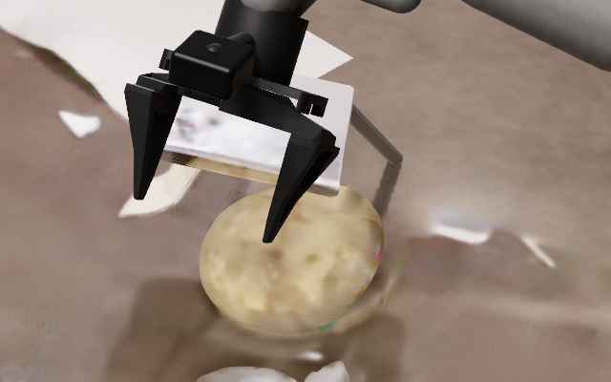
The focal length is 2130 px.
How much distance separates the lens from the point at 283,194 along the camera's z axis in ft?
4.51

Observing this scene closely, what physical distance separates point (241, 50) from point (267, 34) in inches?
2.41

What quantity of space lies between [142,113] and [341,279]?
5.338 feet

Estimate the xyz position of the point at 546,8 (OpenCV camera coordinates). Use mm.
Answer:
(152, -115, 1343)

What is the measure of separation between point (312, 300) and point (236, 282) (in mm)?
110

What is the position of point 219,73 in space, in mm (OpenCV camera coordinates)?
(-52, -71, 1292)

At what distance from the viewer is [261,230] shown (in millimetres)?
3012

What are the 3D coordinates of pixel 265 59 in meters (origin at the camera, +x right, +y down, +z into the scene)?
(-0.025, -0.084, 1.374)

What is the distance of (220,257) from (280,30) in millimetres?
1642

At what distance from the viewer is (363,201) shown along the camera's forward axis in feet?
10.20

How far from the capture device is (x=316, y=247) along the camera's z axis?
3002mm

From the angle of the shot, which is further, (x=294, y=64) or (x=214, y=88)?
(x=294, y=64)

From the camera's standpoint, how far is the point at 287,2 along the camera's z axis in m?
1.37

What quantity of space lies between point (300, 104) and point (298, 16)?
0.07 m

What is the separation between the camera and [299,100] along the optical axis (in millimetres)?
1360

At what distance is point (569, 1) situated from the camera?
4.394 feet

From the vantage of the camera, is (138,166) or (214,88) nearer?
(214,88)

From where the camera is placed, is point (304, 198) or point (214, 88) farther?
point (304, 198)

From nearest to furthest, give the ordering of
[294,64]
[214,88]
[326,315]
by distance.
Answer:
[214,88], [294,64], [326,315]

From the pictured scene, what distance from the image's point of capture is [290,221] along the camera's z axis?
9.937ft

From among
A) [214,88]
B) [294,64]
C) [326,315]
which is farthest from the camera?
[326,315]

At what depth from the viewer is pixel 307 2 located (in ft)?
4.60

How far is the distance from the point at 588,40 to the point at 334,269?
1.67 m
